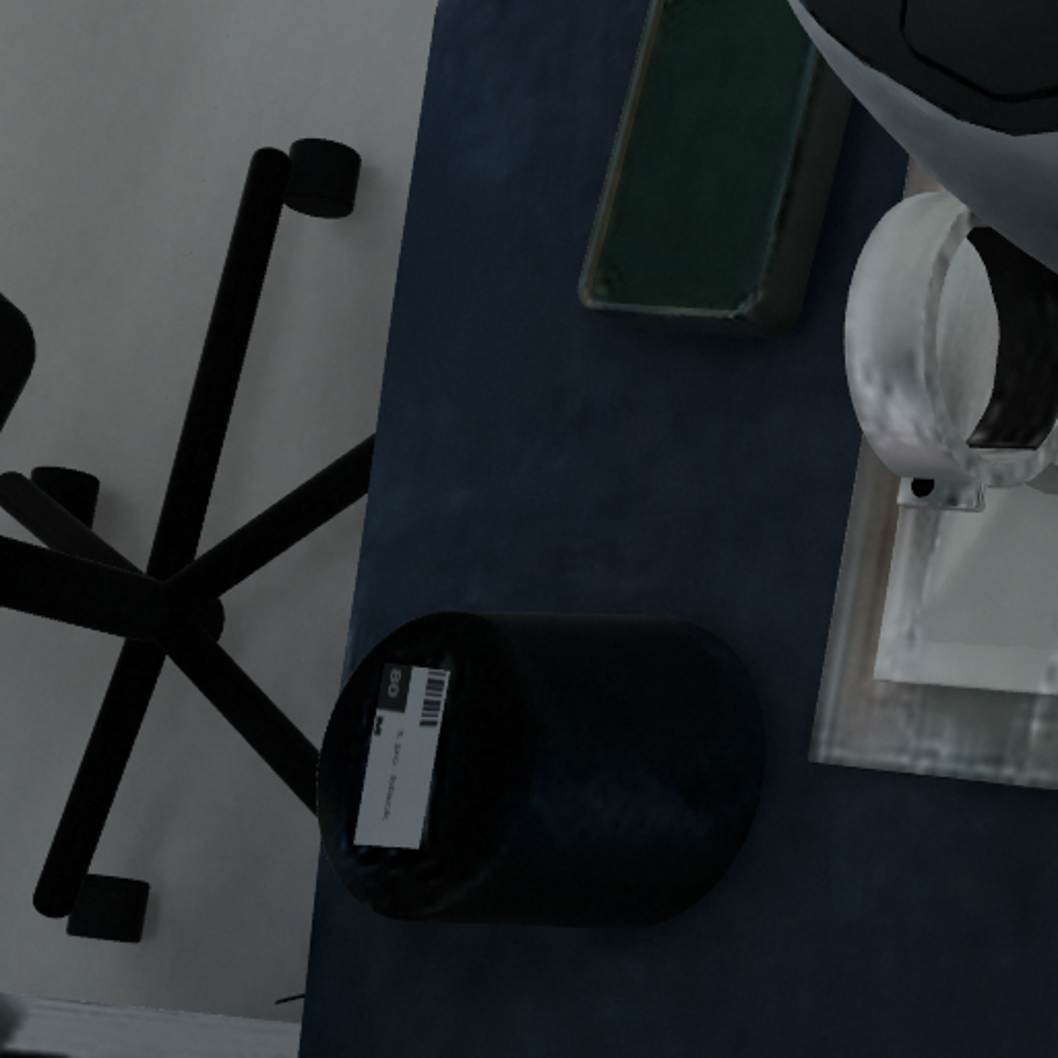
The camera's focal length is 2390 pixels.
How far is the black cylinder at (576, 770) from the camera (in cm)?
65.9
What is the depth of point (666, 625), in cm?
68.2
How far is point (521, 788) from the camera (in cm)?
60.9
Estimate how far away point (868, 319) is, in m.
0.530
